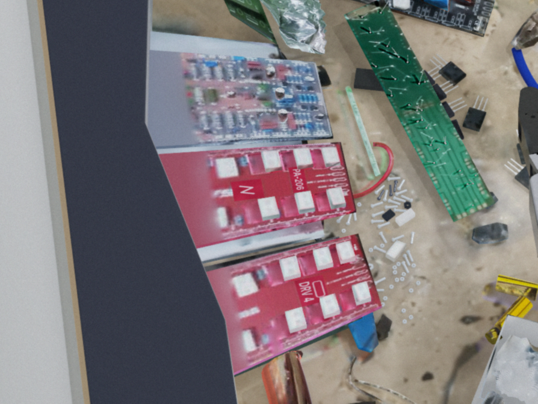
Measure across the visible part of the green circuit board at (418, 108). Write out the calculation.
True size ≈ 5.2 cm
Opposite edges: (399, 119), (438, 98)
Apparent size = √((438 − 399)² + (119 − 98)²) = 44 px
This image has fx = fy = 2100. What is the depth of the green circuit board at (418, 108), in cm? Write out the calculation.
Depth = focal length × true size ÷ apparent size = 2100 × 5.2 ÷ 44 = 248.2 cm
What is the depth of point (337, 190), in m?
2.350
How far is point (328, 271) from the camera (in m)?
2.296
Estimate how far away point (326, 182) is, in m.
2.365
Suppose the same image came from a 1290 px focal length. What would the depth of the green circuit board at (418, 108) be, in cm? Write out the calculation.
Depth = focal length × true size ÷ apparent size = 1290 × 5.2 ÷ 44 = 152.5 cm
